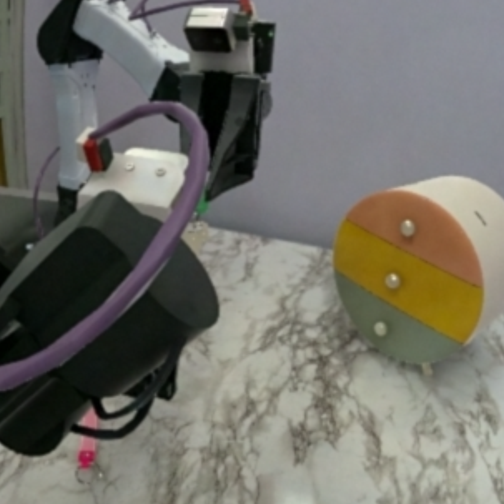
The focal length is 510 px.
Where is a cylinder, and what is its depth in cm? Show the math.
Pixel: (416, 250)
Opposite edges: (367, 196), (484, 327)
Span in pixels = sqrt((484 - 367)^2 + (327 - 196)^2) = 176 px
True span ≈ 22.9 cm
Distance from the camera = focal length * true span / span in pixels = 510 * 22.9 / 176 = 66.4 cm
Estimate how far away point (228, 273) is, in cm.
89.0
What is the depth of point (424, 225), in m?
0.600
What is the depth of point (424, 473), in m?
0.561
